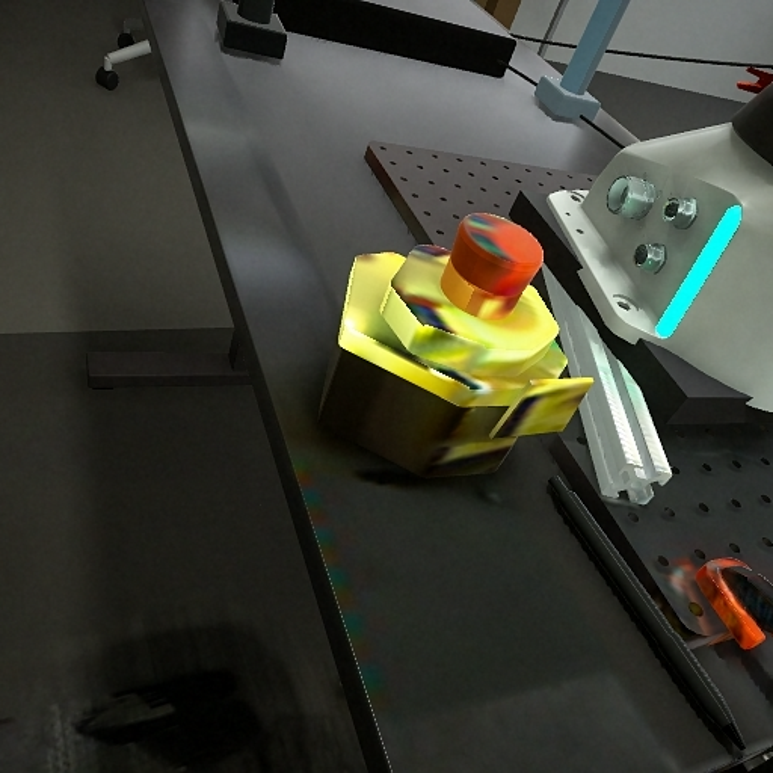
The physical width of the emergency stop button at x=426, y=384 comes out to 117mm.
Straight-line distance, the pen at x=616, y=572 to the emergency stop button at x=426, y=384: 127mm.
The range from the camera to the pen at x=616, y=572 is 322mm.
